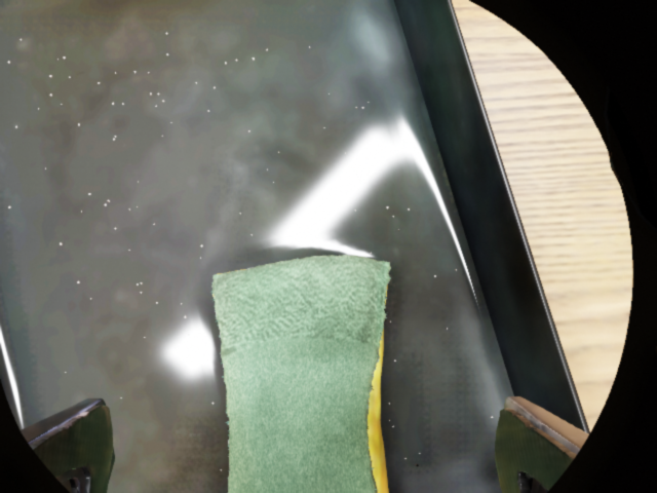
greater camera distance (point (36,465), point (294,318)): point (294,318)
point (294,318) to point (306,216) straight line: 4.3 centimeters
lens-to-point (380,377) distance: 18.3 centimeters
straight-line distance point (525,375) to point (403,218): 6.6 centimeters
